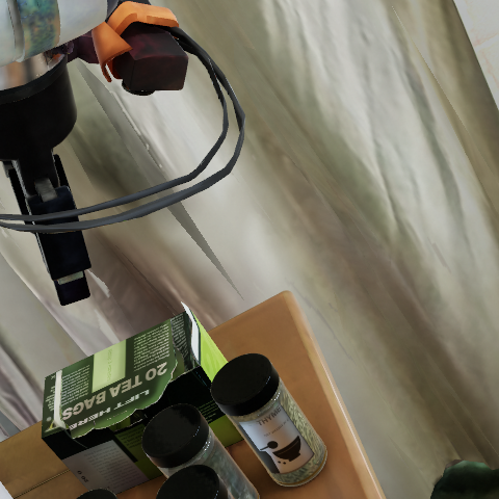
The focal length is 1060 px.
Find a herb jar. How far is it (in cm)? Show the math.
Location: (280, 451)
Edge pixels: (256, 455), (308, 420)
Size in the image = √((308 − 256)² + (455 − 420)²) = 63 px
Physical size ≈ 4.3 cm
Distance from the camera = focal length × physical size ÷ size in the image = 1060 × 4.3 ÷ 63 = 72.3 cm
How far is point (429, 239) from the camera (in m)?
1.40
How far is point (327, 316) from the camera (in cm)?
147.3
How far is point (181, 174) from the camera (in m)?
1.29
